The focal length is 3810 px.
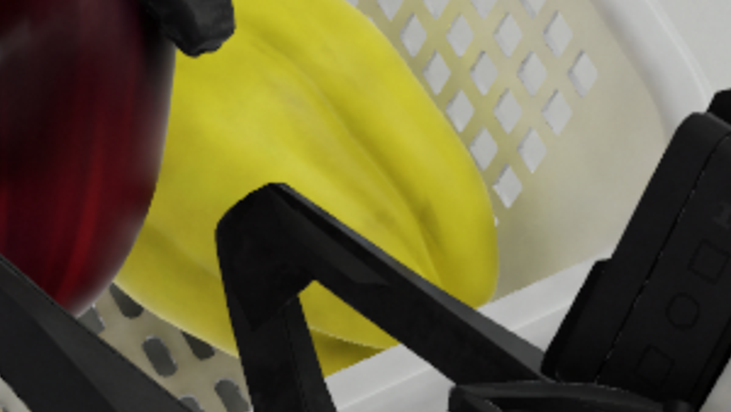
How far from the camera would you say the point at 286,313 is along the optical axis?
2.105 ft

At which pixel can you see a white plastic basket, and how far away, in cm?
(607, 10), 77.0 cm

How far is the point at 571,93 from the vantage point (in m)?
0.786

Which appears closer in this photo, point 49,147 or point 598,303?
point 598,303

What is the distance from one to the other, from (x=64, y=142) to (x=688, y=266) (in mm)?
104

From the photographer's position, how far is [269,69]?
783mm

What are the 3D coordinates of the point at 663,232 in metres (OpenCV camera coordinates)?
(0.042, 0.004, 0.531)

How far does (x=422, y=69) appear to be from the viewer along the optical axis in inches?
32.59

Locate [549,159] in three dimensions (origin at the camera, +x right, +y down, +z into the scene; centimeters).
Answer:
(3.9, -1.0, 79.8)

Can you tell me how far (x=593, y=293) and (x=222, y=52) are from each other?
0.257 meters

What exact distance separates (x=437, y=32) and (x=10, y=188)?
25.6cm

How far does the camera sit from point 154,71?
590 millimetres

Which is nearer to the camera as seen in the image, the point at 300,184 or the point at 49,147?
the point at 49,147

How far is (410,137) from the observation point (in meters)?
0.791

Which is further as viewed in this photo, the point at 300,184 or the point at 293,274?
the point at 300,184

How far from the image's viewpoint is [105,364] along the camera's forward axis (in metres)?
0.528

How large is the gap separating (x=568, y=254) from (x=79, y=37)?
0.772ft

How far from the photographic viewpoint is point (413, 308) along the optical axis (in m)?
0.629
